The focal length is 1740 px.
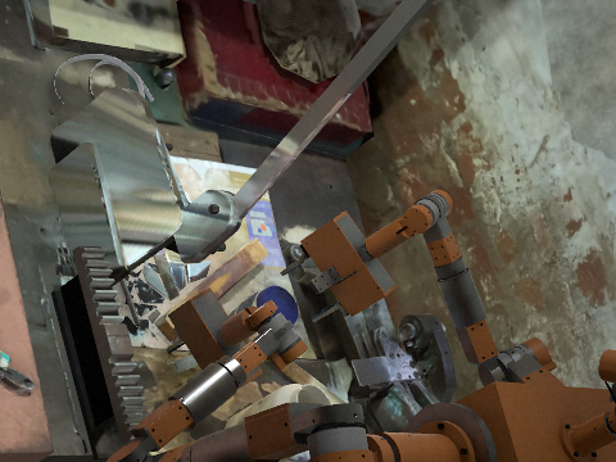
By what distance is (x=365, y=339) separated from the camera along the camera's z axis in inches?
120.94

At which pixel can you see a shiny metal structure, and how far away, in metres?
[127, 163], 2.758 metres

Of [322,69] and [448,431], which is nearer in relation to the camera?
[448,431]

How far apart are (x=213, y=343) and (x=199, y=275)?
324 mm

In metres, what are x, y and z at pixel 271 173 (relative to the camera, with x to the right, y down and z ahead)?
(-0.054, -0.084, 2.556)

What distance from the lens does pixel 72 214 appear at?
2.82 metres

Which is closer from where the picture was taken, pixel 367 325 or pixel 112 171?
pixel 112 171

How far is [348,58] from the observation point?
131.10 inches

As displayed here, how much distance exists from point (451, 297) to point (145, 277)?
20.13 inches

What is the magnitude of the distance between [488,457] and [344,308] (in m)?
0.78

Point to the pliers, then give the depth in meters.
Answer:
(23, 384), 2.564 meters

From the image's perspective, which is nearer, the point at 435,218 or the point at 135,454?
the point at 135,454

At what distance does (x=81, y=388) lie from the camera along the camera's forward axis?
2.70 m

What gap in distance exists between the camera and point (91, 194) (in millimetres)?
2789

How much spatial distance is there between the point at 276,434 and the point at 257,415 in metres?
0.04

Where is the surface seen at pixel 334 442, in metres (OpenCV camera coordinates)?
(0.032, 0.261, 2.145)

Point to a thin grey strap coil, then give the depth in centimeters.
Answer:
(141, 86), 306.7 centimeters

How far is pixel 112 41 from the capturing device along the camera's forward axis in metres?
3.06

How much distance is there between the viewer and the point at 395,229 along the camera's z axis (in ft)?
9.42

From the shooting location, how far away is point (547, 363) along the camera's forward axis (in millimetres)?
2952
